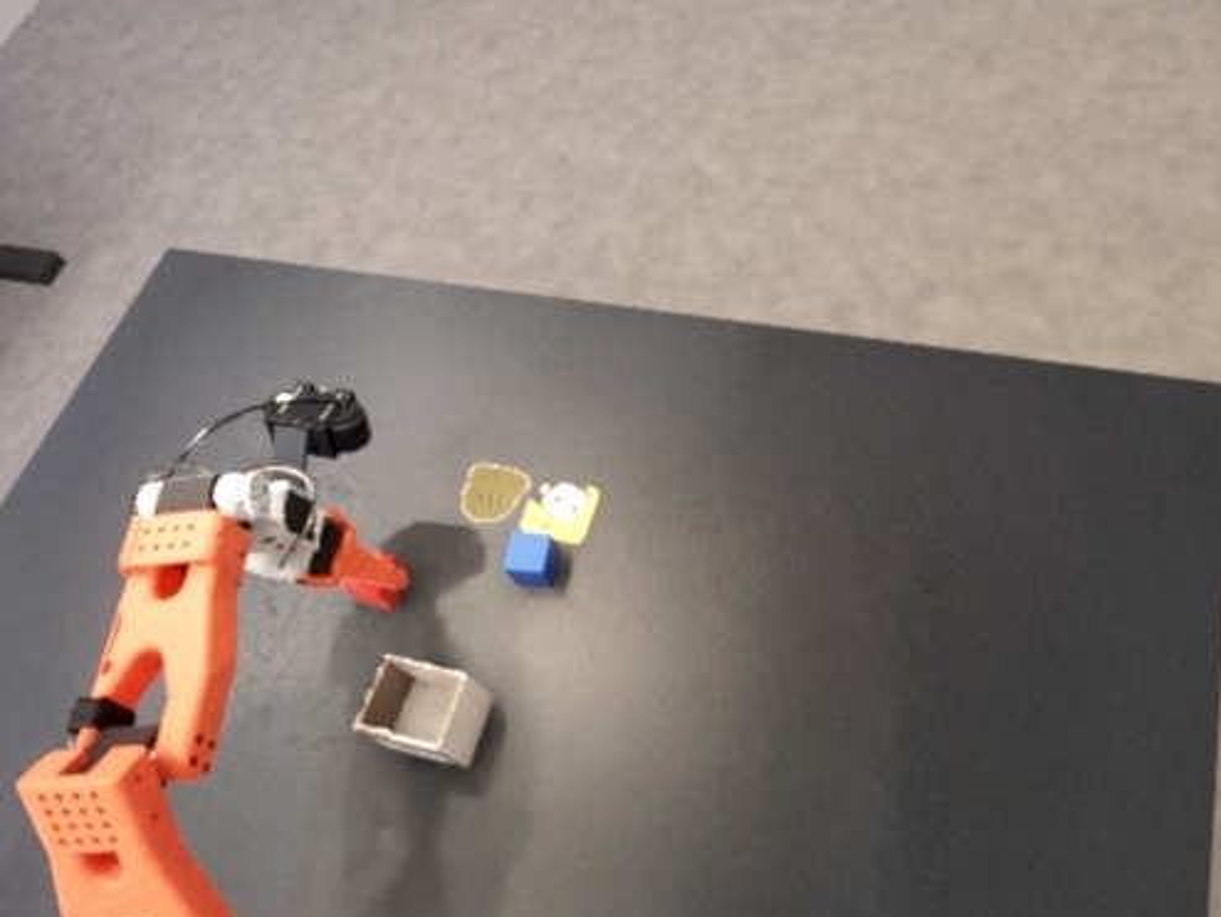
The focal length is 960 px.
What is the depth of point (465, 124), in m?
2.05
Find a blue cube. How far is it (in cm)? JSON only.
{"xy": [522, 552], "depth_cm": 65.2}
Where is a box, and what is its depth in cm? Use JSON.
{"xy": [431, 715], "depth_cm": 63.9}
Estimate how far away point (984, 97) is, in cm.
179.6
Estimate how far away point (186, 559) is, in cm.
47.1
